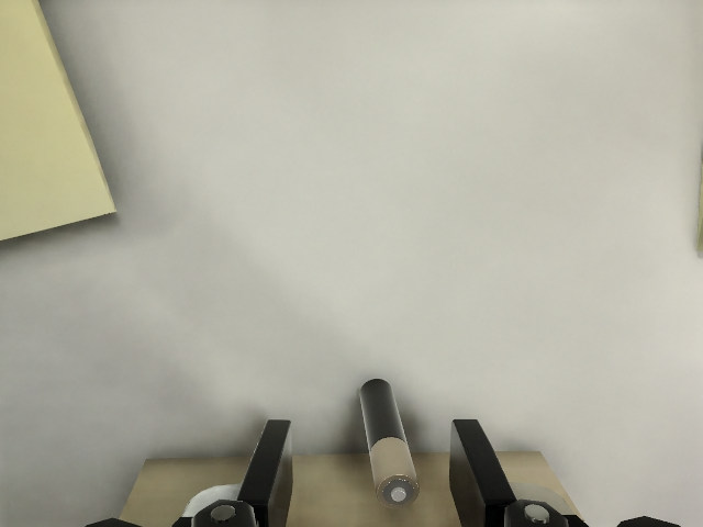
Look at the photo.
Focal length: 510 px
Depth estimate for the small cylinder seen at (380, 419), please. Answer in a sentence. Judging by eye, the small cylinder seen at (380, 419) is 14.2 centimeters from the camera.
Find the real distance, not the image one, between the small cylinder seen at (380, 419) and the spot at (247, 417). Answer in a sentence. The vector from the small cylinder seen at (380, 419) to the spot at (247, 417) has a length of 4.8 centimeters.
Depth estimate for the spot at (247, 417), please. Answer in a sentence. Relative to the camera, the spot at (247, 417) sits at a depth of 16.4 centimeters.
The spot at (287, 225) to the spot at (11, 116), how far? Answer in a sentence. Taking depth into account, the spot at (287, 225) and the spot at (11, 116) are 7.1 centimeters apart.
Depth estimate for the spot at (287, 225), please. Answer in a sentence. The distance between the lens and the spot at (287, 225) is 14.5 centimeters.
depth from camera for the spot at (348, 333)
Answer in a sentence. The distance from the camera to the spot at (348, 333) is 15.7 centimeters.
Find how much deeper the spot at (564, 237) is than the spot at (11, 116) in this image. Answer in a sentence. How much farther the spot at (564, 237) is than the spot at (11, 116) from the camera: 3.3 centimeters.
